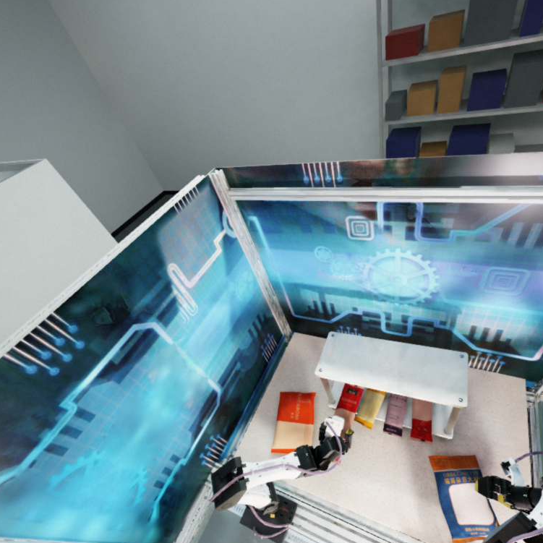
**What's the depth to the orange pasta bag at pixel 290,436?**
1.158 m

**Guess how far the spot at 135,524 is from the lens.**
0.898 m

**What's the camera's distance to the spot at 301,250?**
1.174 m

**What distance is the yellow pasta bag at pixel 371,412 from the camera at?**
1.072 m

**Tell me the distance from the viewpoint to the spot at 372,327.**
1.292 m

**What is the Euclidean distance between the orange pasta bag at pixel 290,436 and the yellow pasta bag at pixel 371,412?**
0.362 m

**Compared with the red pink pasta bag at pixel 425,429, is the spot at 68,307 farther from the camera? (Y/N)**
N

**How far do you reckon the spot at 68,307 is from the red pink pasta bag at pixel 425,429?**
1.180 m

